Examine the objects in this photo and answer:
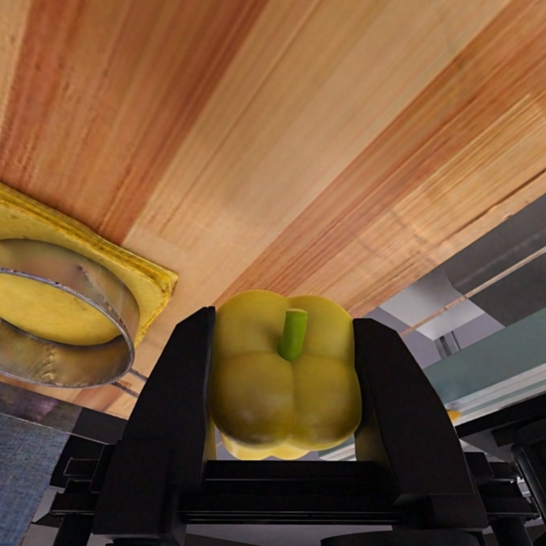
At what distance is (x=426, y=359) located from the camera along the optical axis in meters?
1.170

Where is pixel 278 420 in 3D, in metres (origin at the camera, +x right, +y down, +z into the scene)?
(0.001, 0.036, 0.082)

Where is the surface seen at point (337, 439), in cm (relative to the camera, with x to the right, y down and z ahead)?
(1.6, 4.1, 8.5)

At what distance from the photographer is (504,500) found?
2.80 inches

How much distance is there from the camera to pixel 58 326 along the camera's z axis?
21.2 cm

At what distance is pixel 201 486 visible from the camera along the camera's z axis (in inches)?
2.81

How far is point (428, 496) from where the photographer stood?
0.213ft

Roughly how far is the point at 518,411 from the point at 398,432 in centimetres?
28.6

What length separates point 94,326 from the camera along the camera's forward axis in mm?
213

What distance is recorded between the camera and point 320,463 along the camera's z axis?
76 millimetres

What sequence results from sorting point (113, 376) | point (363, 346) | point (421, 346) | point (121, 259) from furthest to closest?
point (421, 346) > point (113, 376) > point (121, 259) > point (363, 346)

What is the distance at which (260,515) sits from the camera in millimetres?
72

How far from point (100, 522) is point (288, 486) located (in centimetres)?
3.7

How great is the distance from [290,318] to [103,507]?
2.09 inches

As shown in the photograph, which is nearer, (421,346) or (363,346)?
(363,346)

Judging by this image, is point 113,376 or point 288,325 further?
point 113,376

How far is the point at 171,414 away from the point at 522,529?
77mm
